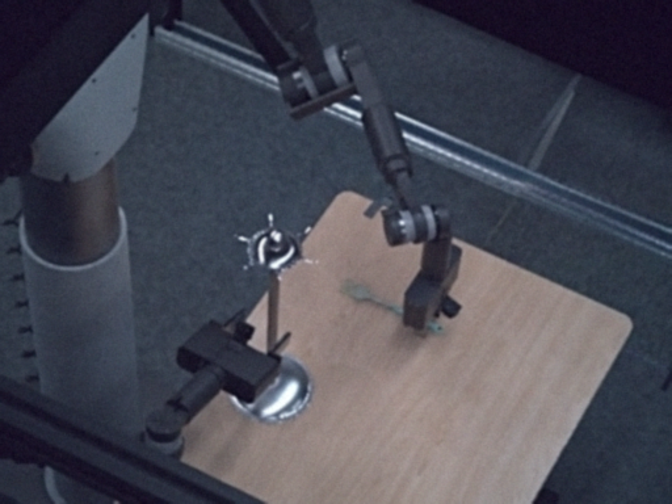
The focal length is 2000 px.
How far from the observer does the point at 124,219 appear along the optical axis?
3364 mm

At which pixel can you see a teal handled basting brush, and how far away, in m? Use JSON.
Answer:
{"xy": [355, 288], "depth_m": 3.559}

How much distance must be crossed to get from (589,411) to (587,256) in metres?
0.41

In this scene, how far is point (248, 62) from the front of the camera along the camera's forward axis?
468.8cm

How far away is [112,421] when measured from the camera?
3.68 metres

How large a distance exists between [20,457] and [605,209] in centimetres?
183.0

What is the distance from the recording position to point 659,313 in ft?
14.16

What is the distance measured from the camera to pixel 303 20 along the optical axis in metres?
3.33

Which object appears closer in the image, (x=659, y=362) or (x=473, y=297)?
(x=473, y=297)

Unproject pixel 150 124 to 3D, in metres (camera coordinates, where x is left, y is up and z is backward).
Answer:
(0.428, 0.295, -4.611)

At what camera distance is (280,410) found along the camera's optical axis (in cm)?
339.2

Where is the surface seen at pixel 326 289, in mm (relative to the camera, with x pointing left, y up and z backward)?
(18, -67, -3565)

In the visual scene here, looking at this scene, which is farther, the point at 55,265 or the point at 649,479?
the point at 649,479

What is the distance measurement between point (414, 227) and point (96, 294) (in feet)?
1.81

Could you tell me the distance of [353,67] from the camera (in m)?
3.40

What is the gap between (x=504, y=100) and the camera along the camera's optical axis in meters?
4.69

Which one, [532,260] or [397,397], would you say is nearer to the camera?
[397,397]

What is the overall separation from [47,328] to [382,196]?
123.5 centimetres
